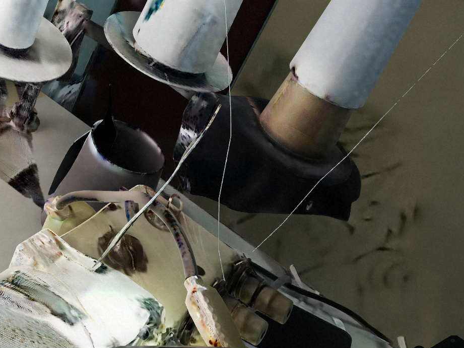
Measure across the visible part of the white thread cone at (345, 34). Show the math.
Physical size ≈ 6.5 cm
Edges: (318, 19), (389, 59)
Size in the image = sqrt((389 - 318)^2 + (59 - 19)^2) = 81 px
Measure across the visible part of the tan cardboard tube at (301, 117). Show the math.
Physical size ≈ 6.6 cm
Edges: (271, 99), (338, 139)
Size in the image = sqrt((338 - 271)^2 + (139 - 99)^2) = 78 px
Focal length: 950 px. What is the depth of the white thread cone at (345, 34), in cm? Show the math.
Distance = focal length * physical size / size in the image = 950 * 6.5 / 81 = 76.2 cm
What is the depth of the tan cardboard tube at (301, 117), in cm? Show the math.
Distance = focal length * physical size / size in the image = 950 * 6.6 / 78 = 80.4 cm
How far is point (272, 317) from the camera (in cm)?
60.6
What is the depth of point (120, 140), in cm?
83.5
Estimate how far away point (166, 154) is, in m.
1.267
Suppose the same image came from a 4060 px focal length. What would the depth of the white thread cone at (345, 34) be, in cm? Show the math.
Distance = focal length * physical size / size in the image = 4060 * 6.5 / 81 = 325.8 cm
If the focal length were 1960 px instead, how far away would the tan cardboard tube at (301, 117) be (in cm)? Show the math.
Distance = focal length * physical size / size in the image = 1960 * 6.6 / 78 = 165.8 cm
